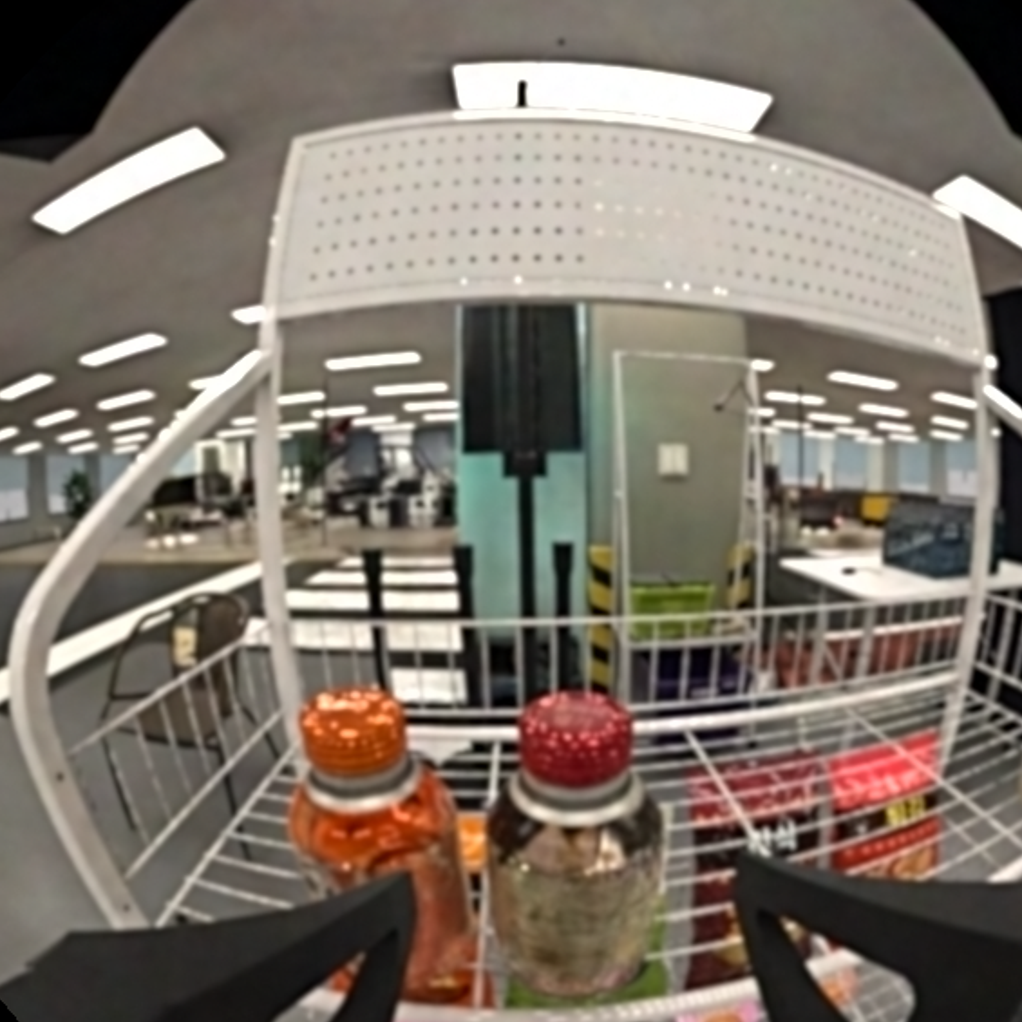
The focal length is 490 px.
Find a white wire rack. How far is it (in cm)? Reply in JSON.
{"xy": [348, 295], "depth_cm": 31.4}
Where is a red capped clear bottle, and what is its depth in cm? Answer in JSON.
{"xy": [561, 890], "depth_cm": 12.5}
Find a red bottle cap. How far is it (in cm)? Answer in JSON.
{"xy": [597, 747], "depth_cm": 13.4}
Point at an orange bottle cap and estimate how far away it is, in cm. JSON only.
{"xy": [360, 737], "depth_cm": 13.6}
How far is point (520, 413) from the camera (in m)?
1.171
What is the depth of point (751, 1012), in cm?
38.1
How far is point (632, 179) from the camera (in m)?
0.311
